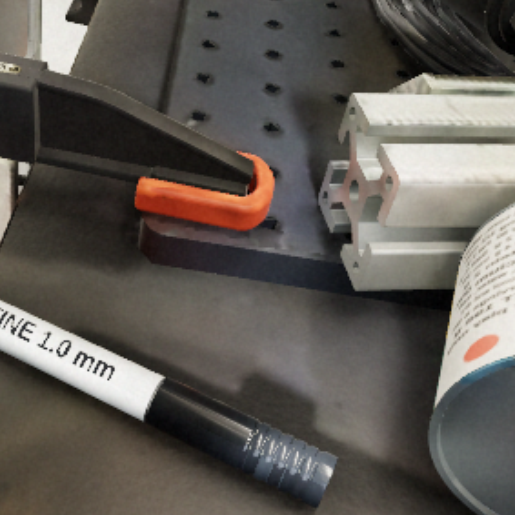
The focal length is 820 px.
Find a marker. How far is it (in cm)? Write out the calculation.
Pixel: (4, 335)
Opposite edges: (0, 350), (20, 309)
Span in pixels = sqrt((20 - 0)^2 + (350 - 309)^2) = 46 px
Real span: about 1.2 cm
Distance = focal length * real span / span in pixels = 820 * 1.2 / 46 = 21.4 cm
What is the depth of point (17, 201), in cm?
25.9
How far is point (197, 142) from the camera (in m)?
0.234
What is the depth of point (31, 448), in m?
0.193
